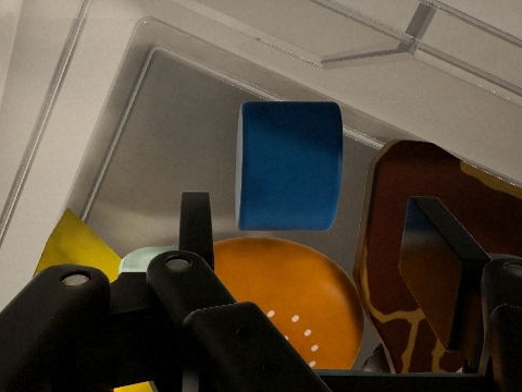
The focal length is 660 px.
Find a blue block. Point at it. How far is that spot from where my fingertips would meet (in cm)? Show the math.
Where the fingertips would meet: at (303, 227), depth: about 17.3 cm
Blue block: at (276, 178), depth: about 19.1 cm
Forward = object depth - fingertip depth = 19.1 - 17.3 = 1.8 cm
Right of the fingertips: about -0.5 cm
Down from the fingertips: about -1.3 cm
Straight-line distance = sqrt(forward^2 + right^2 + down^2) = sqrt(1.8^2 + (-0.5)^2 + (-1.3)^2) = 2.3 cm
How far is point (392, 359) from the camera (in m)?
0.218
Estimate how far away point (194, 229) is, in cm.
14.3
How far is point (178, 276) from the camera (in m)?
0.118
